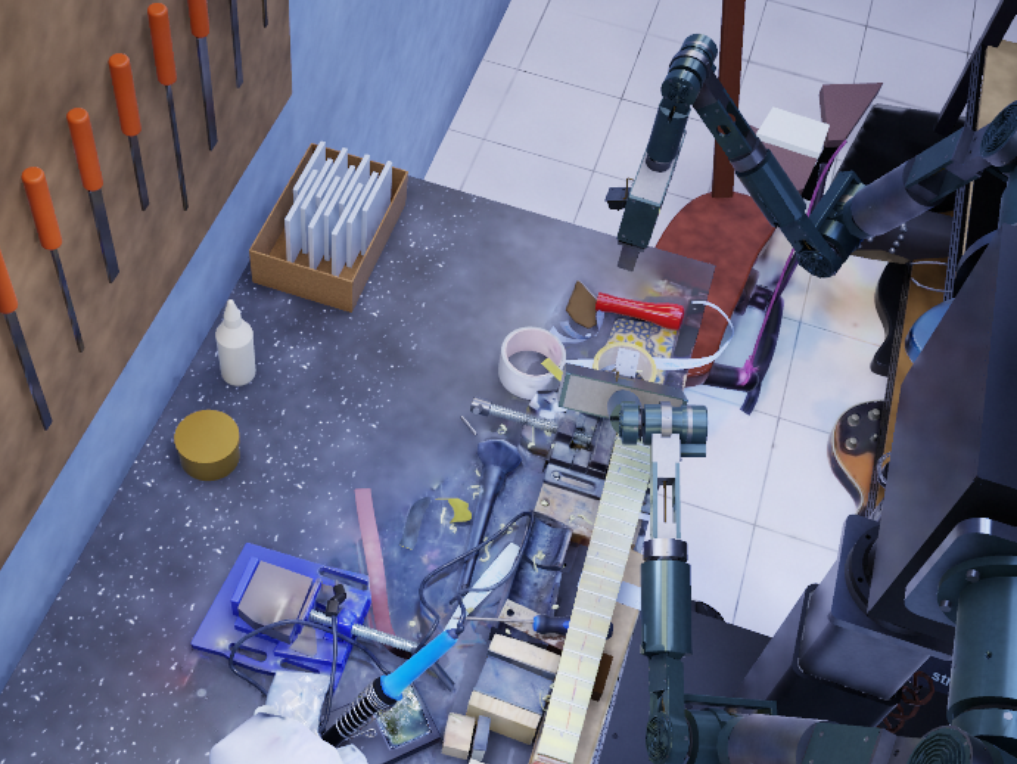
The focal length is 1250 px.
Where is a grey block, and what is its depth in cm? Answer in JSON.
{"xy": [273, 587], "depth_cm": 152.2}
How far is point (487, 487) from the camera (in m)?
1.66
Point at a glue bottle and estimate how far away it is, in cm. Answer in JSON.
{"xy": [240, 356], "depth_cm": 168.9}
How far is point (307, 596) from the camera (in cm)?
152.9
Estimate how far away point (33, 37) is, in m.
1.15
